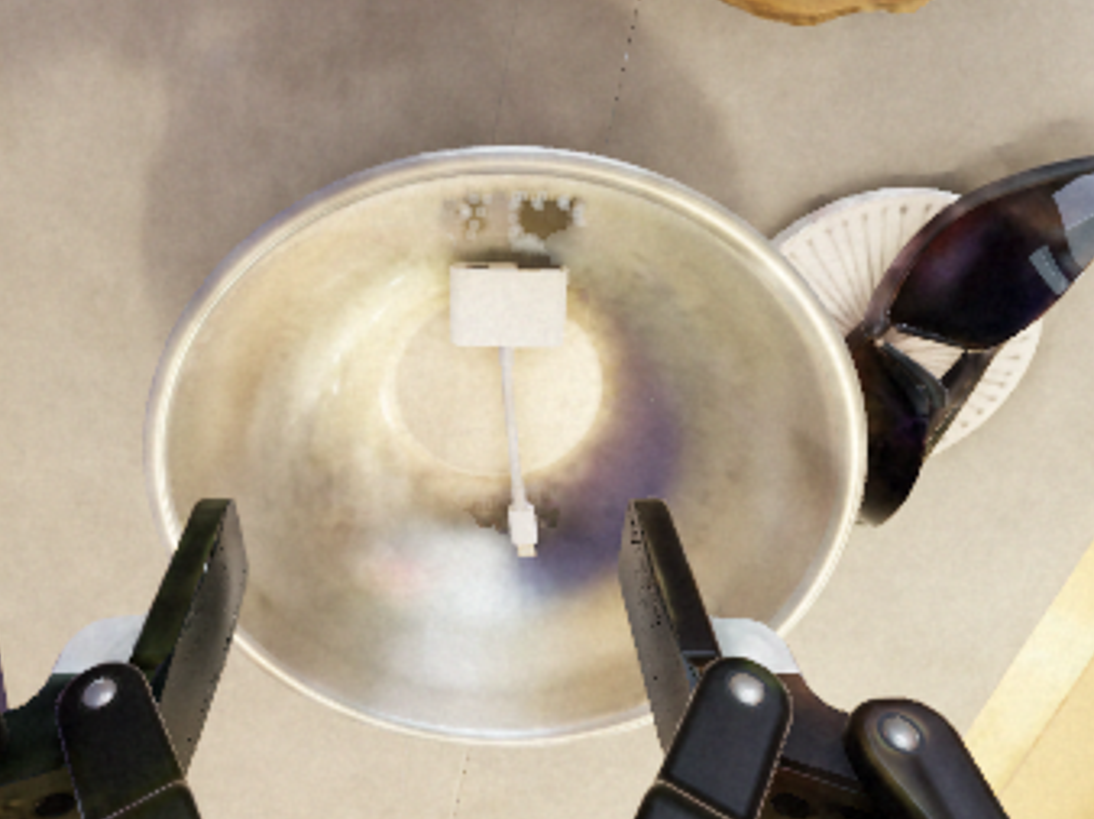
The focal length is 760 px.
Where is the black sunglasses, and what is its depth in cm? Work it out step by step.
Pixel: (982, 244)
Edges: (893, 260), (1002, 347)
Size in pixels = sqrt((1002 - 893)**2 + (347 - 260)**2) = 139 px
Physical size ~ 4.0 cm
Depth = focal length * physical size / size in pixels = 760 * 4.0 / 139 = 21.9 cm
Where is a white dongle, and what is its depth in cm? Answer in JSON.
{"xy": [496, 292], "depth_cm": 24.3}
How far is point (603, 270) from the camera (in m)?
0.246
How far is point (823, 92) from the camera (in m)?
0.228
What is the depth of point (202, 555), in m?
0.129
